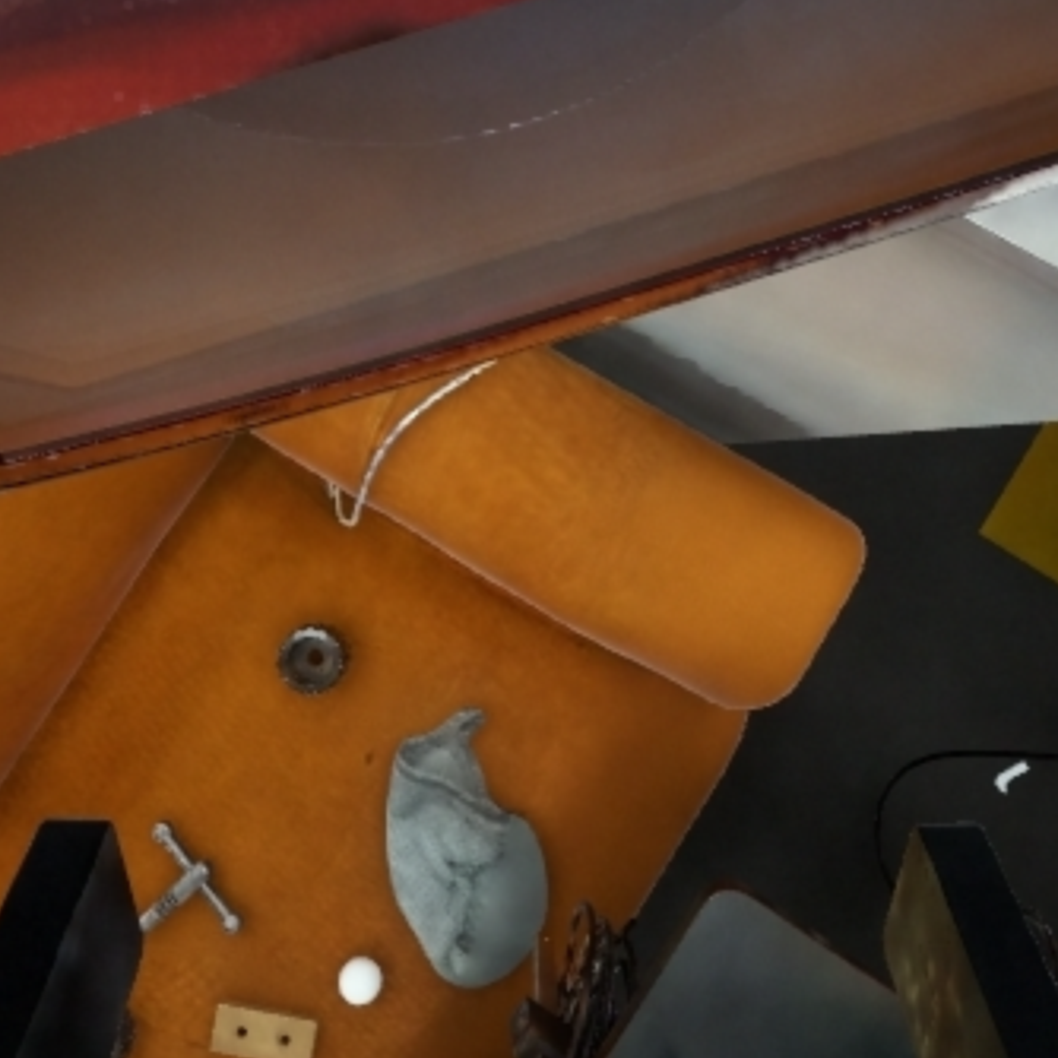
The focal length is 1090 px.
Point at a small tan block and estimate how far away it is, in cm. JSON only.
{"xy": [264, 1024], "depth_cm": 93.4}
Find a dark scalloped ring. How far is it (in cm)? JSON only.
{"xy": [340, 657], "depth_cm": 93.4}
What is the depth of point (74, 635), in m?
0.904
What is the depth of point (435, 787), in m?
0.933
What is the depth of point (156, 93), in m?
0.083
